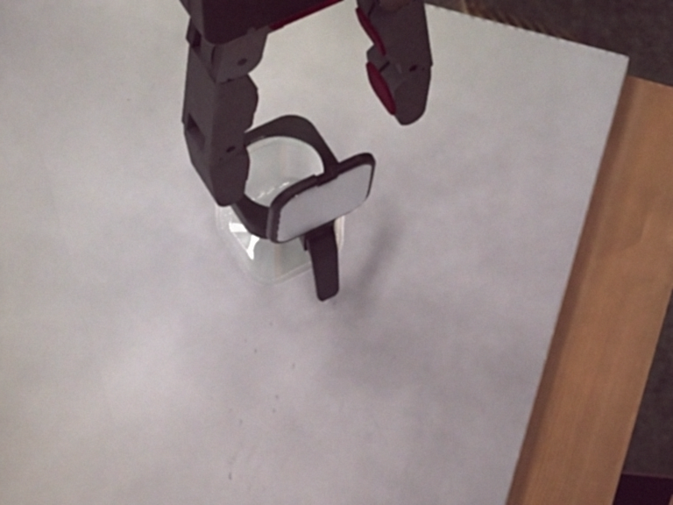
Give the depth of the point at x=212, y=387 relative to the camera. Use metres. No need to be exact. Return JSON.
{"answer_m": 1.6}
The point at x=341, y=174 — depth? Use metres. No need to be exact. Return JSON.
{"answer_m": 1.5}
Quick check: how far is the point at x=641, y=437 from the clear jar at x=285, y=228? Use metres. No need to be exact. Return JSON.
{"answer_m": 0.9}
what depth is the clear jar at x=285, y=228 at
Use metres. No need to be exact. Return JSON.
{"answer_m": 1.5}
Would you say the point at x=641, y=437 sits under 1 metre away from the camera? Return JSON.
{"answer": false}
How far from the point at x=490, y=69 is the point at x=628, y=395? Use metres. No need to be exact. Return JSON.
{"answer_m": 0.3}
